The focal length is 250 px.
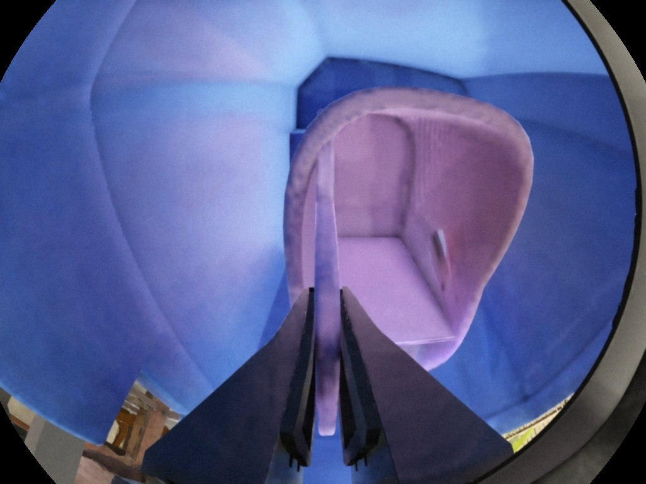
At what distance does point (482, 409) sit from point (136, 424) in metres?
1.468

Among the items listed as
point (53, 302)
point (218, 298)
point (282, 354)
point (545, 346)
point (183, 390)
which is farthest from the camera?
point (545, 346)

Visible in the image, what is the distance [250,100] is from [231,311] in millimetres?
132

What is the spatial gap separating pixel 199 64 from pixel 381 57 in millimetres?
202

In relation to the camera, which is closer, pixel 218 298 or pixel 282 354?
pixel 282 354

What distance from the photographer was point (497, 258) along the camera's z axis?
127mm

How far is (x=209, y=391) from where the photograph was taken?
101 millimetres

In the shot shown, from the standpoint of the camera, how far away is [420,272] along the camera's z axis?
0.235 metres

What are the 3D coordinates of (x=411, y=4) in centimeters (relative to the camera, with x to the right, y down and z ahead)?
(4.1, -11.1, 7.2)

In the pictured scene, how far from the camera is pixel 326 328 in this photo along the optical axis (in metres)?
0.062

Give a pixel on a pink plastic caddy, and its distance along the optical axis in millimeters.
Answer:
[436,215], 200 millimeters

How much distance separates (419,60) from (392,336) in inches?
9.73

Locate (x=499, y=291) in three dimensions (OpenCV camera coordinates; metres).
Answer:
(0.198, 0.055, 0.225)

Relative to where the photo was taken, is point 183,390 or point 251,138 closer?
point 183,390

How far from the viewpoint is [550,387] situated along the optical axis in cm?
12.3

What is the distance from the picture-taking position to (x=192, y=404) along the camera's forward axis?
81mm

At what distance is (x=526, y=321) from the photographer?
17.8 centimetres

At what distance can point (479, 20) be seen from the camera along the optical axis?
0.069 meters
